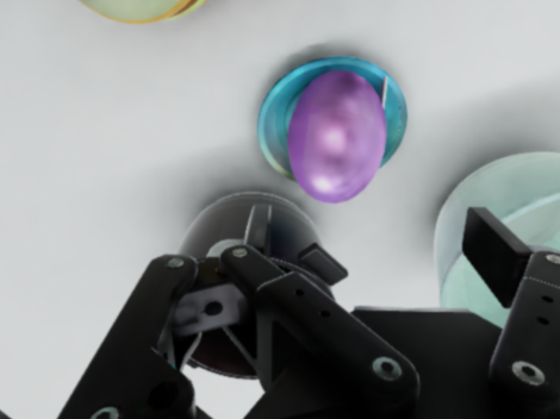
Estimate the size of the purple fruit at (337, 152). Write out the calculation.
Physical size ~ 7.7 cm
Opposite edges: (337, 70), (337, 203)
Apparent size = 203 - 70 = 133 px
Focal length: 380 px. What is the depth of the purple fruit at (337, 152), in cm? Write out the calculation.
Distance from the camera = focal length * physical size / apparent size = 380 * 7.7 / 133 = 22.0 cm
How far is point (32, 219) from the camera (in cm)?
29.5
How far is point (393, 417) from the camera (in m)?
0.066
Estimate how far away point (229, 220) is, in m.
0.247
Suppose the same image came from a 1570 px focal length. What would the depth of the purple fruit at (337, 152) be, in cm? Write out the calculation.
Distance from the camera = focal length * physical size / apparent size = 1570 * 7.7 / 133 = 90.9 cm
